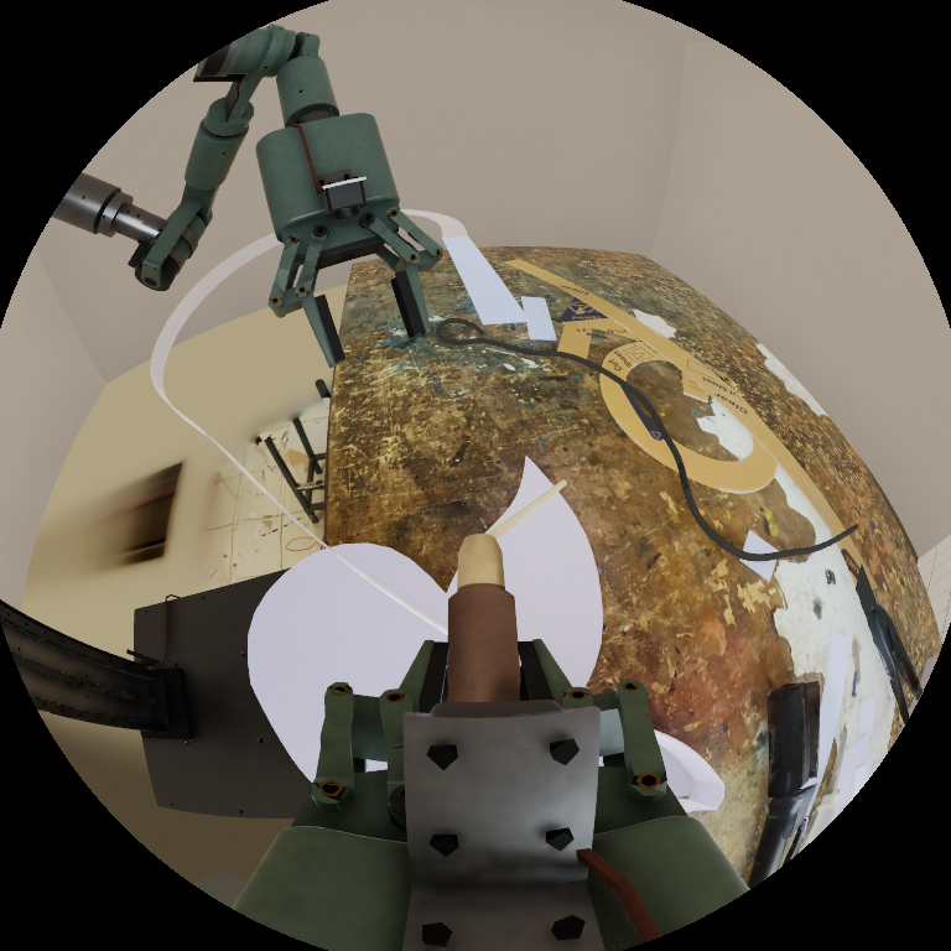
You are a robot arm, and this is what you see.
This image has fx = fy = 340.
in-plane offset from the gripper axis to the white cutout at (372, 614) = 9.6 centimetres to the left, 3.2 centimetres down
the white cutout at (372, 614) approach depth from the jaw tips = 13.0 centimetres
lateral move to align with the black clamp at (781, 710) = 29.4 centimetres to the right
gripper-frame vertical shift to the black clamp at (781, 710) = 13.7 centimetres down
